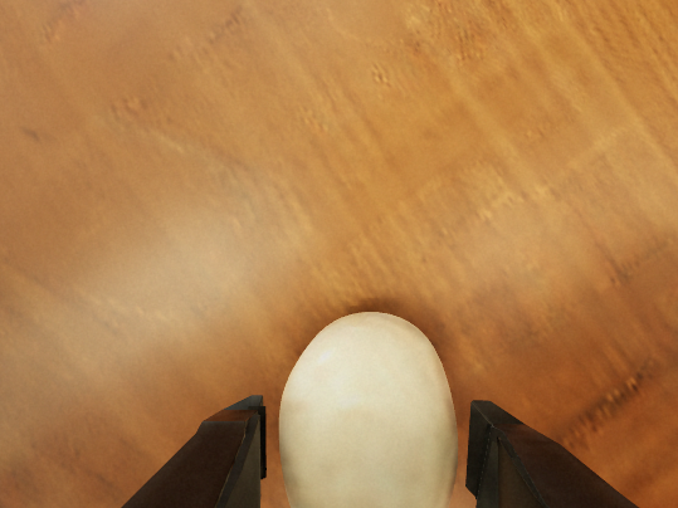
left shift needed to align gripper with the spot at pixel (54, 54)? Answer yes or no. yes
For a straight-on approach to the spot at pixel (473, 38), what lateral and vertical repositioning does the gripper need first? [m] right 0.038, up 0.117
Tool frame: the spot at pixel (54, 54)'s up/down offset from the tool axis? [m] up 0.112
In which direction and by how much should the end effector translate sideways to align with the spot at pixel (171, 38)? [m] left 0.066
